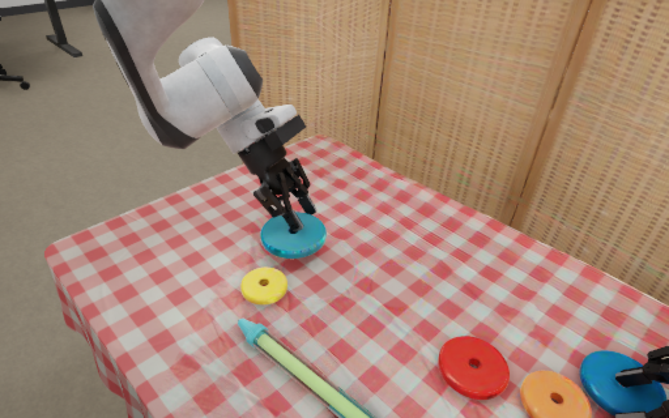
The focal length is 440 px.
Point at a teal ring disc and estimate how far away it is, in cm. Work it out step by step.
Pixel: (281, 233)
Edge pixels: (260, 235), (326, 235)
Apparent size = 326 − 260 = 66 px
True size ≈ 11.6 cm
Depth = focal length × true size ÷ apparent size = 440 × 11.6 ÷ 66 = 77.3 cm
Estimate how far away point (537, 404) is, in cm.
58.5
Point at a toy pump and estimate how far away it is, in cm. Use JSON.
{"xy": [337, 400], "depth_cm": 56.3}
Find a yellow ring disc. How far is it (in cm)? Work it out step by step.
Pixel: (255, 277)
Edge pixels: (240, 286), (287, 286)
Apparent size = 287 − 240 = 47 px
True size ≈ 7.7 cm
Depth = focal length × true size ÷ apparent size = 440 × 7.7 ÷ 47 = 72.1 cm
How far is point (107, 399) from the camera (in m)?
1.325
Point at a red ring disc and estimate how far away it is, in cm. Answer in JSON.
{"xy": [464, 382], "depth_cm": 60.7}
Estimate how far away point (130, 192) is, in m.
2.174
